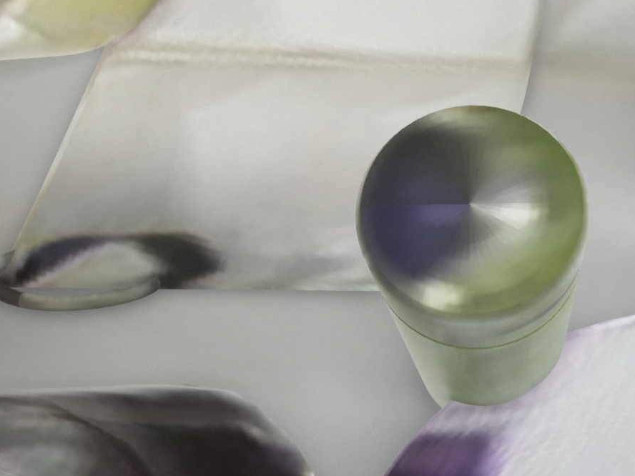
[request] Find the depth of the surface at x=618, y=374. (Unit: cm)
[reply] 38.7cm
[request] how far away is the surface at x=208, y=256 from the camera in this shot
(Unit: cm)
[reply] 49.8cm
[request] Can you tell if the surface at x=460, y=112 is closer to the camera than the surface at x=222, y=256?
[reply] yes
